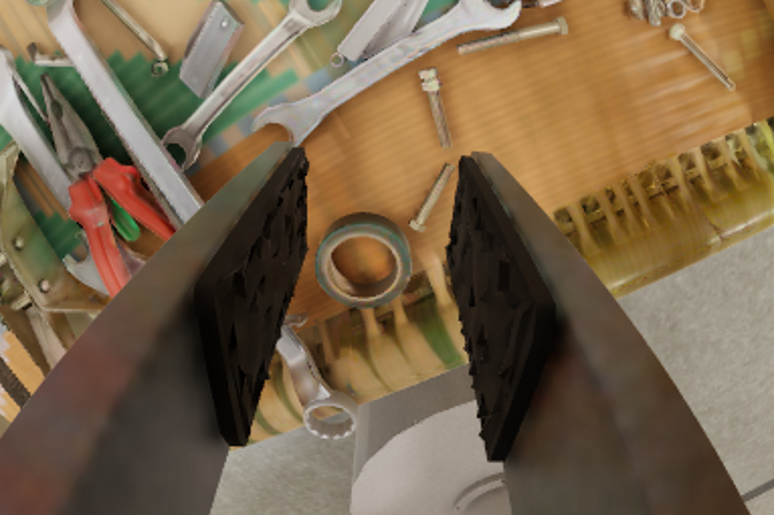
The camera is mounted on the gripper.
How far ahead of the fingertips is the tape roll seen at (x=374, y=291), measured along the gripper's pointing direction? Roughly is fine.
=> around 5 in
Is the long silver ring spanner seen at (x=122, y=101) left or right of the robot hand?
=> left
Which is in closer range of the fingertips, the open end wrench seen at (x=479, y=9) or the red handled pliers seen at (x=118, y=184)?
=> the open end wrench
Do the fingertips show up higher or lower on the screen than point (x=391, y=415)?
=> higher
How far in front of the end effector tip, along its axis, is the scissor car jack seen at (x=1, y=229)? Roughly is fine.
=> around 5 in
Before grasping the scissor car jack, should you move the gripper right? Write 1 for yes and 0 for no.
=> 0
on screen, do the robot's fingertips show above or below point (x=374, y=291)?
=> above
